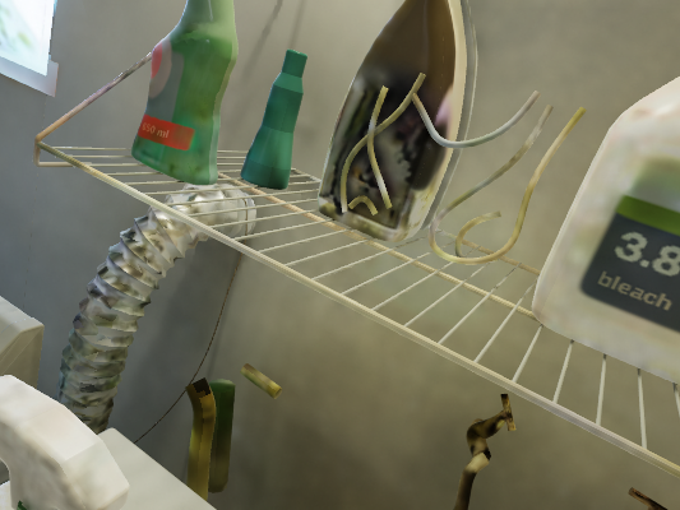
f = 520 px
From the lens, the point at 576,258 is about 41 centimetres away.
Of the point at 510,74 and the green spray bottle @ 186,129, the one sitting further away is the point at 510,74.
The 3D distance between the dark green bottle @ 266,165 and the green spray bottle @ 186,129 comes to 10 centimetres.
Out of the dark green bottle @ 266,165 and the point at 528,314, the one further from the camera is the dark green bottle @ 266,165.
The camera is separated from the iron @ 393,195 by 52 centimetres.
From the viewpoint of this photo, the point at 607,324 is 41 centimetres away.
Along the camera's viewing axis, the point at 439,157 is 52 centimetres out.
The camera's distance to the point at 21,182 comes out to 107 centimetres.
